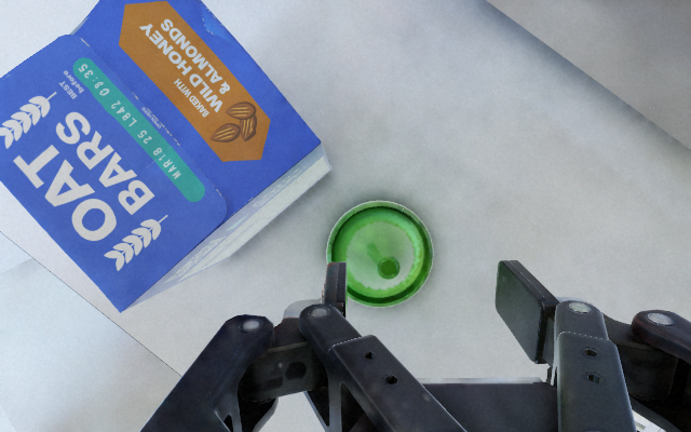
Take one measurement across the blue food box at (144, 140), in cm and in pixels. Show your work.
Real span ≈ 11.9 cm
Edges: (57, 38), (237, 249)
Span in pixels = √((237 − 57)² + (249 − 38)²) = 277 px
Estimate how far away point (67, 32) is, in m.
0.282
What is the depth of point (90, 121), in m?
0.150
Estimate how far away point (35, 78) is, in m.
0.148
